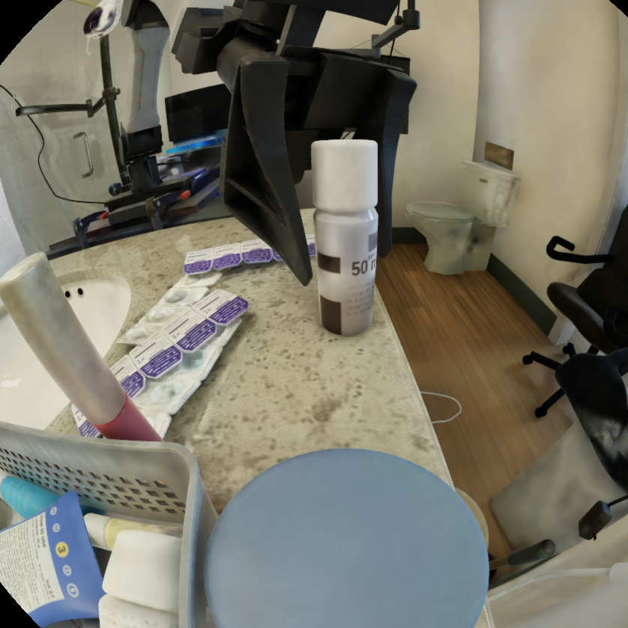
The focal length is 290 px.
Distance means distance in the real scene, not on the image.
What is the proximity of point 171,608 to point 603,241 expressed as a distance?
1.734 m

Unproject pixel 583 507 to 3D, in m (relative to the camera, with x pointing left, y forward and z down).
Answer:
(-0.592, 0.340, 0.432)

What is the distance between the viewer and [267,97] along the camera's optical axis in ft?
0.348

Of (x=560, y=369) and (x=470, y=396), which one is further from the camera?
(x=470, y=396)

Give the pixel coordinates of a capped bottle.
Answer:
(335, 241)

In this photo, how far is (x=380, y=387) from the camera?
0.510 ft

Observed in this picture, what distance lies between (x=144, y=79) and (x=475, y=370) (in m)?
1.559

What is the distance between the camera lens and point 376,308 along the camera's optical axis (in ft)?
0.701

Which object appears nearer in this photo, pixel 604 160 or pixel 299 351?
pixel 299 351

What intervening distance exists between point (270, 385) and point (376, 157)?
0.137m

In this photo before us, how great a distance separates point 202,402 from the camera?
154 mm

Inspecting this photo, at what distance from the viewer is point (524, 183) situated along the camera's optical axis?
1.400 metres

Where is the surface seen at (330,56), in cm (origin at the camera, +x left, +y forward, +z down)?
(-0.5, 11.0, -13.3)

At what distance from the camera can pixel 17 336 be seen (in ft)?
1.071

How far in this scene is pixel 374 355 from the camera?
0.176 m

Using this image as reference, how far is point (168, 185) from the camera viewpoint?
1.563ft

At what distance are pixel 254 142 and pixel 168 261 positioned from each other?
0.789 ft

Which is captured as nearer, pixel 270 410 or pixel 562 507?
pixel 270 410
